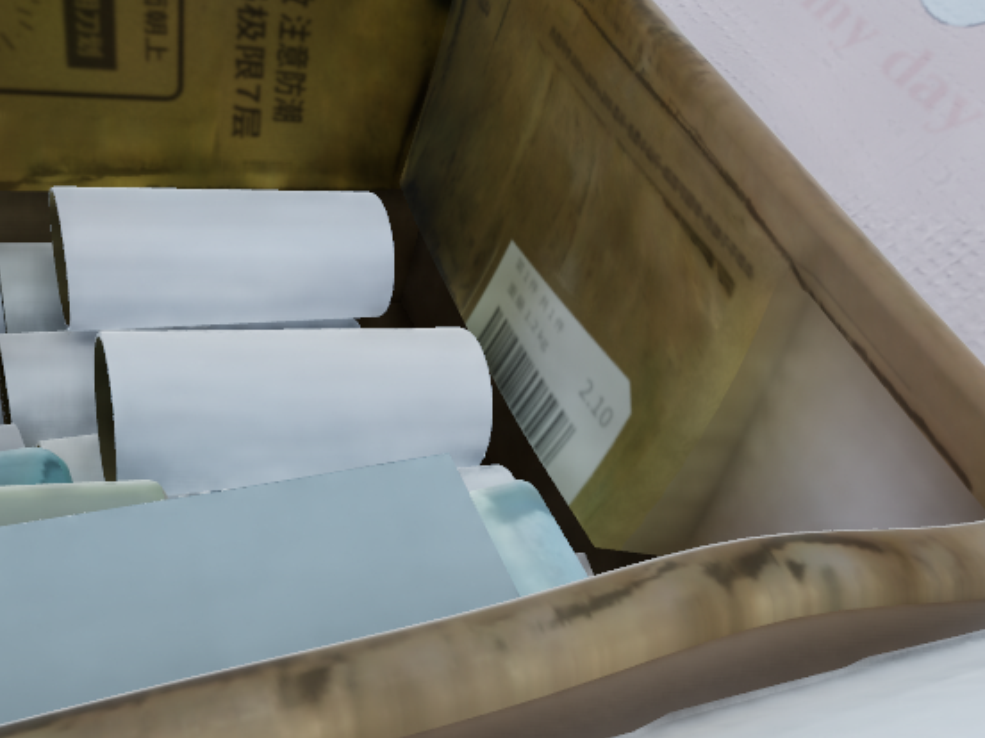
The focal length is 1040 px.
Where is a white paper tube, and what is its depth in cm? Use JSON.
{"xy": [102, 252], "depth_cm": 31.0}
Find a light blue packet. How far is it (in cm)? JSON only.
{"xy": [504, 505], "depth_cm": 21.5}
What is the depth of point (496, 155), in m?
0.341
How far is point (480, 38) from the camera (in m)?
0.344
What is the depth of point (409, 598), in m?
0.192
